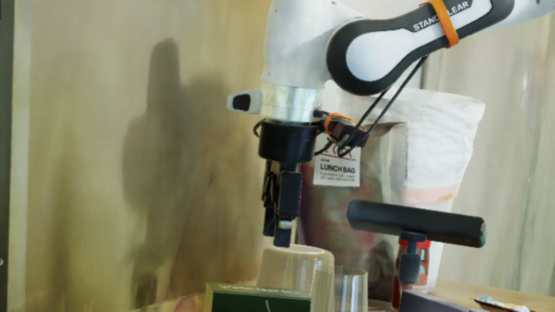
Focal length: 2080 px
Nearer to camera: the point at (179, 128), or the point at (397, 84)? the point at (179, 128)
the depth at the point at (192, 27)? 2.94 m
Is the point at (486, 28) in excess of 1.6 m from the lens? yes
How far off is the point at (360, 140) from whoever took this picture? 2.70 m
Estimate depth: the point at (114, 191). 2.76 m
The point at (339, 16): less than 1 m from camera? no
